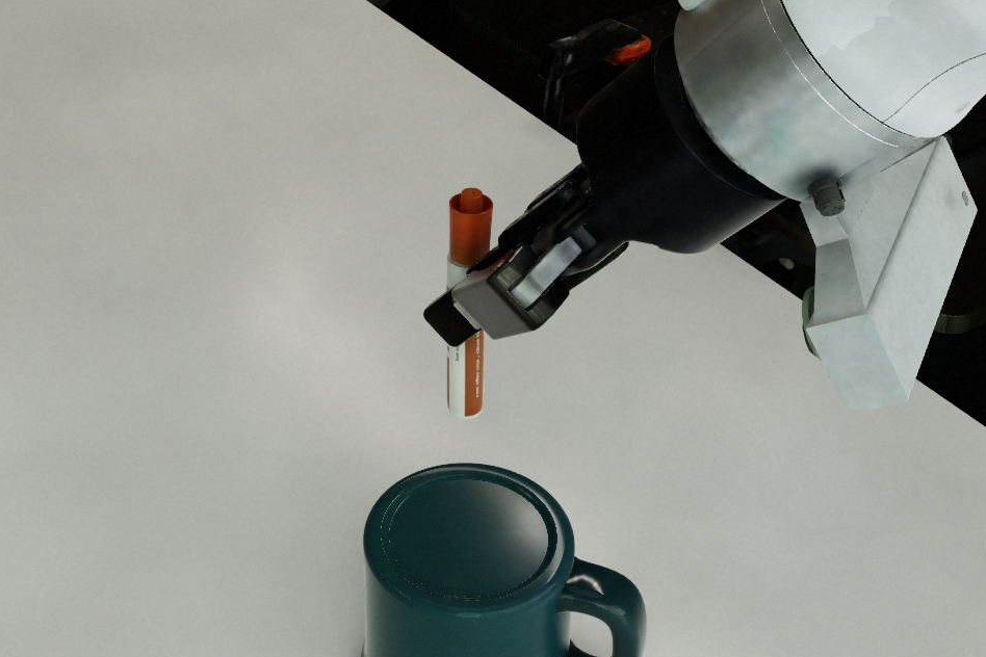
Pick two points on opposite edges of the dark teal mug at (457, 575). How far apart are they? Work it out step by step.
Physical size ≈ 11.9 cm
Opposite edges: (364, 575), (623, 575)
Size in pixels = 623 - 364 = 259 px
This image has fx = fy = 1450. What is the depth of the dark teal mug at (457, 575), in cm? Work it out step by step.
Distance = focal length * physical size / size in pixels = 1450 * 11.9 / 259 = 66.6 cm
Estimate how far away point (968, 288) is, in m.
0.929
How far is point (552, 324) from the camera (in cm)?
95.5
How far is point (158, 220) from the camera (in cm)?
107.9
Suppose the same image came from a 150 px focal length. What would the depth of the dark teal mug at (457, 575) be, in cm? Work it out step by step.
Distance = focal length * physical size / size in pixels = 150 * 11.9 / 259 = 6.9 cm
